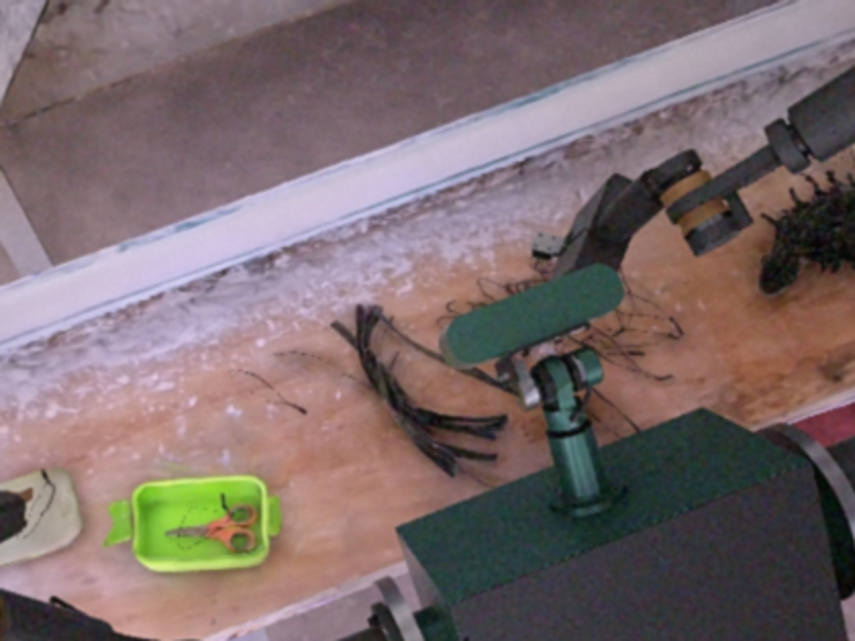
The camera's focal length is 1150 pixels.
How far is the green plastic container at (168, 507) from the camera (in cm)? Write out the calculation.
Actual span ≈ 17.9 cm
Opposite edges: (134, 526), (281, 519)
Span in pixels = √((281 − 134)² + (526 − 519)²) = 147 px
Distance from the camera = focal length × actual span / span in pixels = 1150 × 17.9 / 147 = 140.0 cm
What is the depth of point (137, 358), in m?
1.586
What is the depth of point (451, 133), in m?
1.647
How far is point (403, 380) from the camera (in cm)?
150.4
